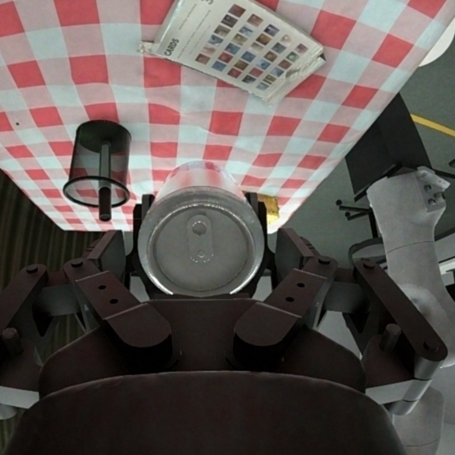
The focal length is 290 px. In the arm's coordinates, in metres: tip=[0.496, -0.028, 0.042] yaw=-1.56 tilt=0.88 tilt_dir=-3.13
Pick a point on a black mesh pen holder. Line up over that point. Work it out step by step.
Black mesh pen holder: pixel (100, 139)
Where the gripper would land: (198, 172)
Error right in the picture: about -0.123 m
Error up in the picture: about -0.137 m (as if seen from straight overhead; perspective puts the point's pixel above the landing spot)
Picture right, in the arm's axes = (cos(yaw), sin(yaw)) = (cos(-1.56), sin(-1.56)) = (0.011, -1.000)
Picture up, in the arm's axes = (-sin(yaw), cos(yaw)) = (1.000, 0.011)
Move = error right * picture right + error up * picture up = -0.123 * (0.011, -1.000) + (-0.137) * (1.000, 0.011) = (-0.138, 0.121) m
Goal = tip + move = (0.496, -0.028) + (-0.138, 0.121) = (0.358, 0.093) m
Length of the move = sqrt((-0.138)^2 + 0.121^2) = 0.184 m
Lined up before moving (within 0.02 m)? 0.184 >= 0.02, so no
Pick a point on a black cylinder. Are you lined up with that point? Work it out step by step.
Black cylinder: pixel (106, 214)
Where the gripper would land: (198, 172)
Error right in the picture: about -0.101 m
Error up in the picture: about -0.132 m
Picture right, in the arm's axes = (cos(yaw), sin(yaw)) = (cos(-1.56), sin(-1.56)) = (0.011, -1.000)
Picture up, in the arm's axes = (-sin(yaw), cos(yaw)) = (1.000, 0.011)
Move = error right * picture right + error up * picture up = -0.101 * (0.011, -1.000) + (-0.132) * (1.000, 0.011) = (-0.133, 0.100) m
Goal = tip + move = (0.496, -0.028) + (-0.133, 0.100) = (0.363, 0.072) m
Length of the move = sqrt((-0.133)^2 + 0.100^2) = 0.166 m
Lined up (within 0.02 m)? 0.166 >= 0.02, so no
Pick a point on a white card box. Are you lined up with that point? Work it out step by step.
White card box: pixel (283, 51)
Where the gripper would land: (198, 172)
Error right in the picture: about 0.088 m
Error up in the picture: about -0.022 m (as if seen from straight overhead; perspective puts the point's pixel above the landing spot)
Picture right, in the arm's axes = (cos(yaw), sin(yaw)) = (cos(-1.56), sin(-1.56)) = (0.011, -1.000)
Picture up, in the arm's axes = (-sin(yaw), cos(yaw)) = (1.000, 0.011)
Move = error right * picture right + error up * picture up = 0.088 * (0.011, -1.000) + (-0.022) * (1.000, 0.011) = (-0.021, -0.088) m
Goal = tip + move = (0.496, -0.028) + (-0.021, -0.088) = (0.475, -0.116) m
Length of the move = sqrt((-0.021)^2 + (-0.088)^2) = 0.090 m
Lined up (within 0.02 m)? 0.090 >= 0.02, so no
